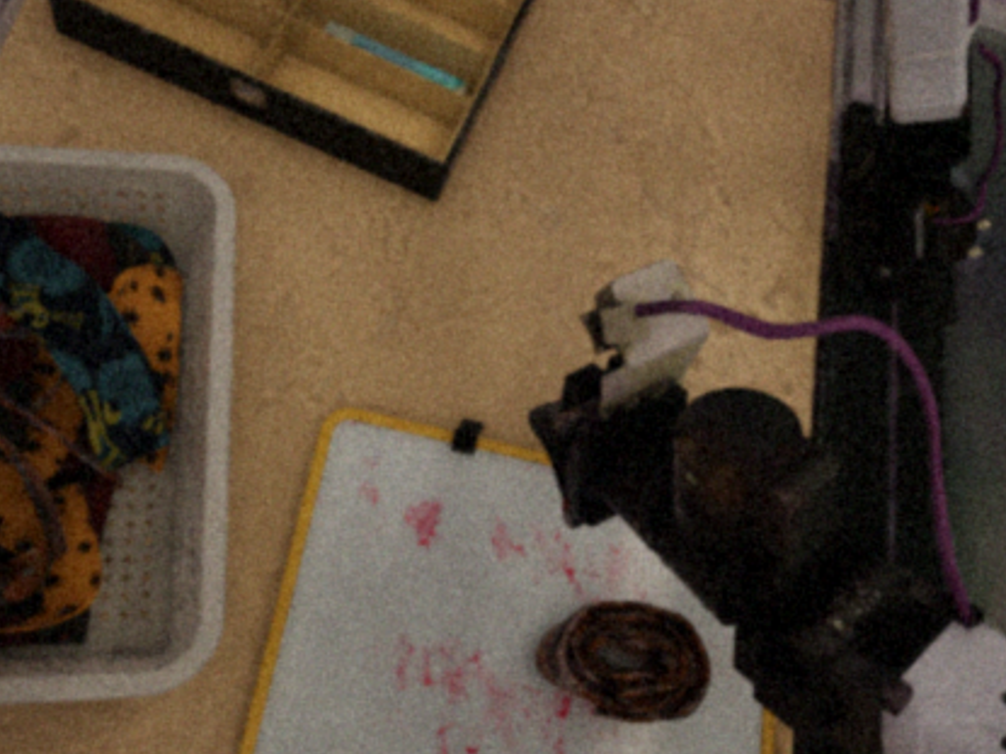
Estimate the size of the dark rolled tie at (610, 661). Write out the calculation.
Real size ≈ 11.5 cm
Opposite edges: (533, 661), (710, 661)
Size in pixels = 710 - 533 = 177 px
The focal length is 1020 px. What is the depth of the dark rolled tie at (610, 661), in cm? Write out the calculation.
Distance from the camera = focal length · real size / size in pixels = 1020 · 11.5 / 177 = 66.3 cm
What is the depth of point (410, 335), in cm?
78.7
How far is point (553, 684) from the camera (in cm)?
67.9
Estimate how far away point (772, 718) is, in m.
0.72
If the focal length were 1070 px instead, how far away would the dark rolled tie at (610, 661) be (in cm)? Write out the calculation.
Distance from the camera = focal length · real size / size in pixels = 1070 · 11.5 / 177 = 69.5 cm
